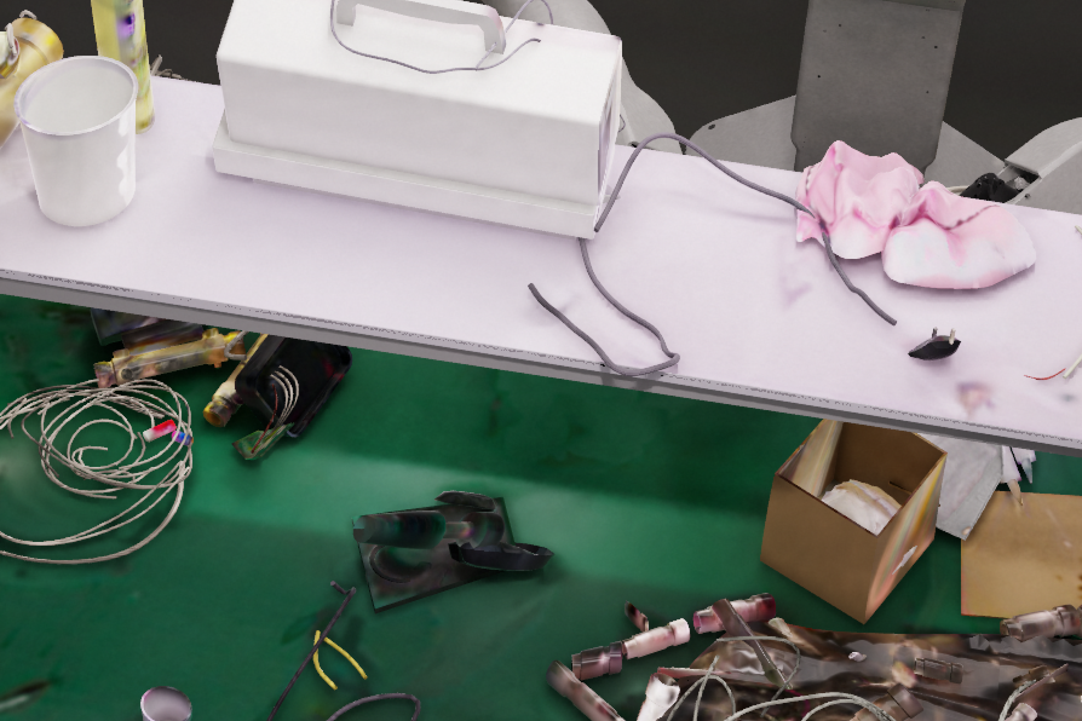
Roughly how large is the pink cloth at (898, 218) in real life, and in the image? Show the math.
Physical span ≈ 24.7 cm
Edges: (801, 179), (1024, 269)
Span in the image = √((1024 - 801)² + (269 - 179)²) = 240 px
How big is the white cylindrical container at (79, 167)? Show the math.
Physical span ≈ 17.0 cm
Edges: (75, 56), (75, 225)
Span in the image = 225 - 56 = 169 px
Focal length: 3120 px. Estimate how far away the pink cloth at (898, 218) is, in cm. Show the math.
Distance from the camera = focal length · physical span / span in the image = 3120 · 24.7 / 240 = 321.1 cm
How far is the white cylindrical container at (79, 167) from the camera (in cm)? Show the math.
Distance from the camera = focal length · physical span / span in the image = 3120 · 17.0 / 169 = 313.8 cm
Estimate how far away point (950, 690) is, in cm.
332.6
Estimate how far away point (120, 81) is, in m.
3.072
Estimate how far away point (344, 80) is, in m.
2.984
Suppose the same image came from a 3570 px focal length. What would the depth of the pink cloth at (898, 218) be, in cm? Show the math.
Distance from the camera = focal length · physical span / span in the image = 3570 · 24.7 / 240 = 367.4 cm
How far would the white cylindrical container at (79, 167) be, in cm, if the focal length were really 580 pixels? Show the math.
Distance from the camera = focal length · physical span / span in the image = 580 · 17.0 / 169 = 58.3 cm
